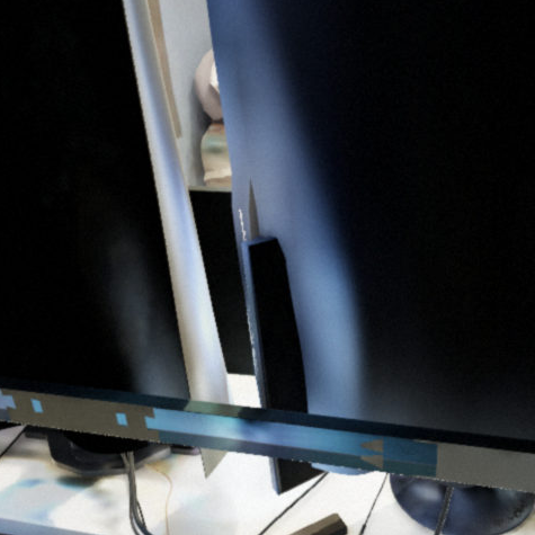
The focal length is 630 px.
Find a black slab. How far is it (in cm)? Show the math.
Pixel: (259, 259)
Opposite edges: (252, 328), (295, 322)
Apparent size = sqrt((295 - 252)^2 + (328 - 322)^2) = 43 px
Actual size: about 4.7 cm
Depth = focal length * actual size / apparent size = 630 * 4.7 / 43 = 68.9 cm
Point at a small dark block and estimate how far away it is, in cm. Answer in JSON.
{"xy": [331, 523], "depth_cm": 83.7}
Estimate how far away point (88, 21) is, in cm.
65.4
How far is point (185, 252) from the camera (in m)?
0.664
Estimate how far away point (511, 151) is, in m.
0.558
